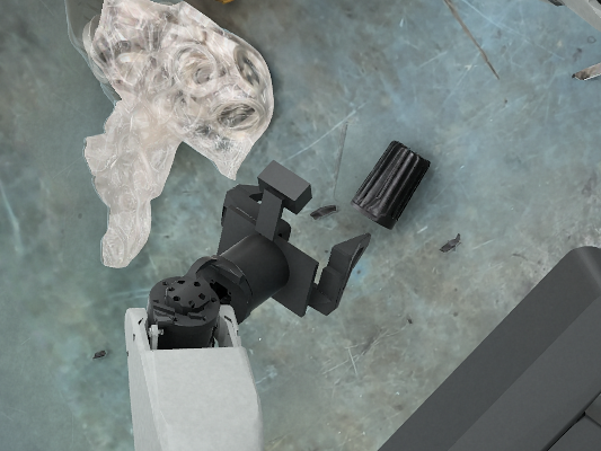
Input: Compute the depth of point column 459, row 251 in camera coordinates. I need it in m. Just the number.
Output: 1.73
Input: Does point column 333, row 184 lie beyond 1.3 metres of the camera? Return a boolean.
Output: true
Input: Estimate the camera's range to point column 139, row 321. I need it in m. Just the number.
Output: 1.54
Input: How far off is point column 433, row 316 from whoever took this picture? I need it in m. Just the number.
Output: 1.74
Input: Guess how far point column 374, row 351 is from the lens. I need it in m. Just the number.
Output: 1.76
